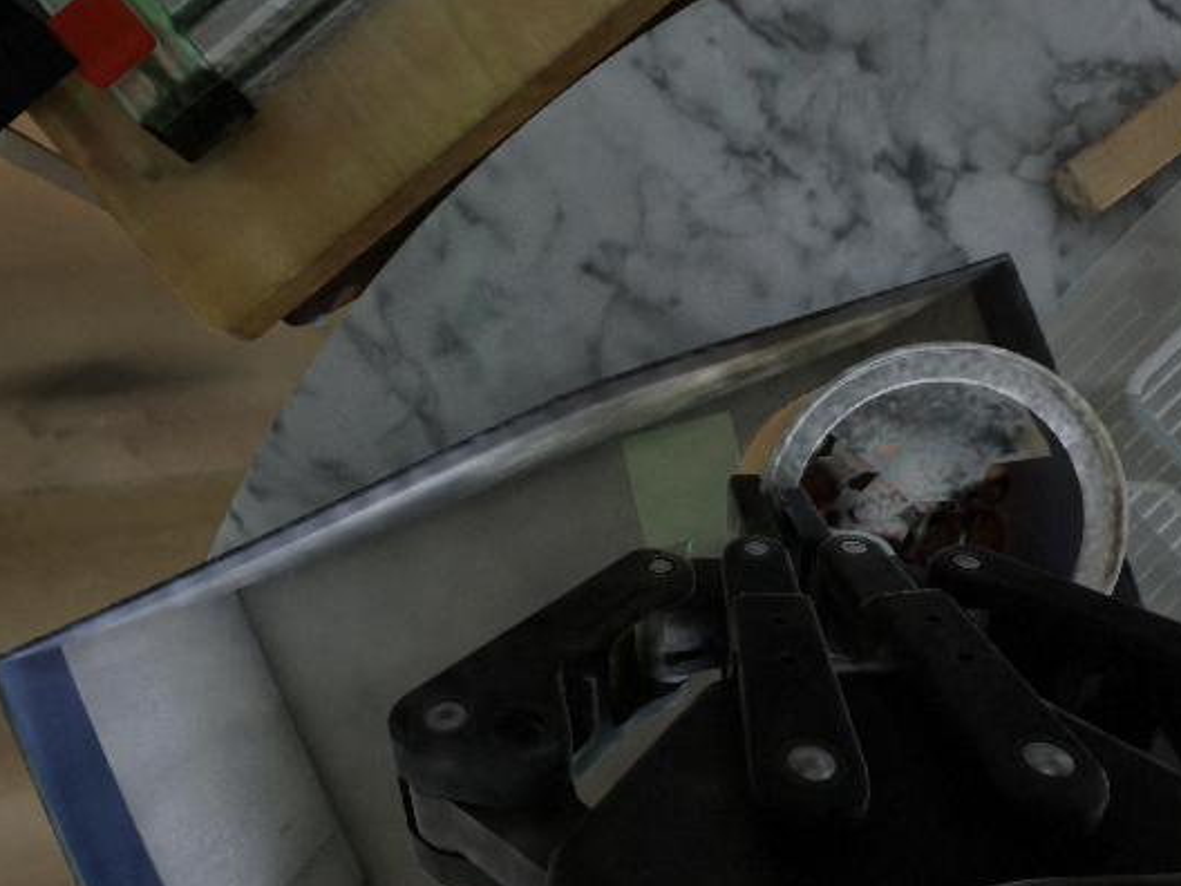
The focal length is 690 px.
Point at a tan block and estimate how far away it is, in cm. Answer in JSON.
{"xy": [1153, 146], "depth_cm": 28.7}
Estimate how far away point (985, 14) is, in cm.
29.7
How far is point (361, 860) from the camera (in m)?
0.313
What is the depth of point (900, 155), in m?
0.300
